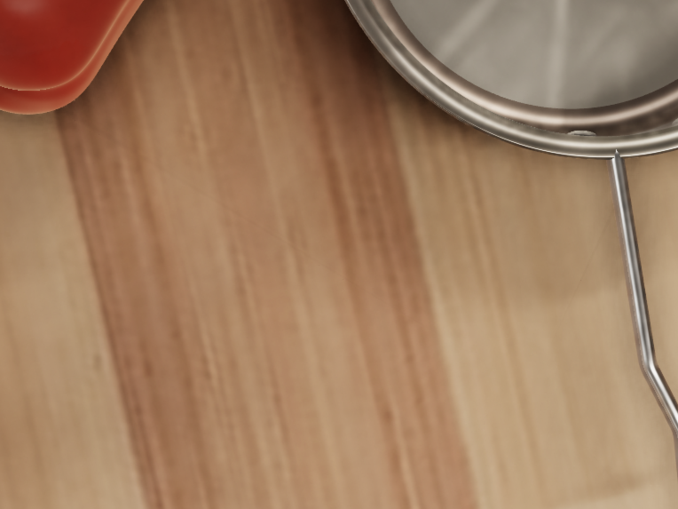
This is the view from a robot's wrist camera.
The depth of point (316,413) is 22 cm.
The camera depth at the silver metal pan seen at (470,3) is 23 cm.
In the real scene, point (160,13) and the silver metal pan seen at (470,3) are separated by 6 cm, point to point.
Judging by eye, point (160,13) is 22 cm from the camera.
